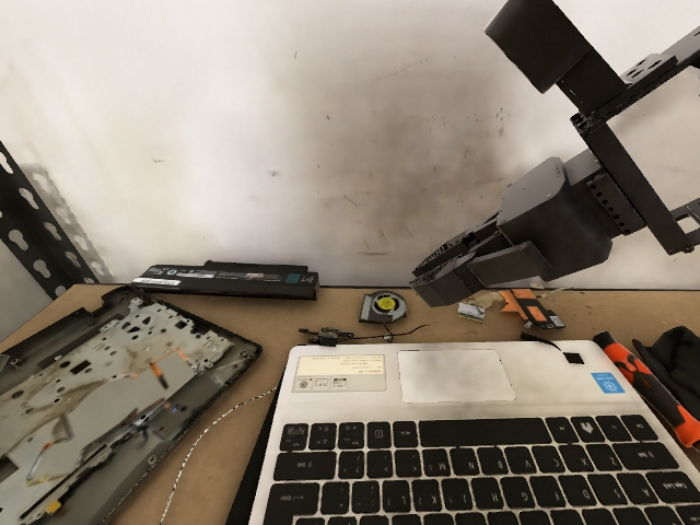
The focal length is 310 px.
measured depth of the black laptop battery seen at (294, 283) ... 34.6 centimeters
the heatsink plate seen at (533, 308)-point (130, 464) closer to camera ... Point (130, 464)
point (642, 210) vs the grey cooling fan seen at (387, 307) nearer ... Point (642, 210)
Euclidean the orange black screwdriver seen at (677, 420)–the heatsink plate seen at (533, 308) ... 13.2 centimeters
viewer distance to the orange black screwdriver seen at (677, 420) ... 20.1 centimeters
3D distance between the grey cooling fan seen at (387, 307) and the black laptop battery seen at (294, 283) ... 10.6 centimeters
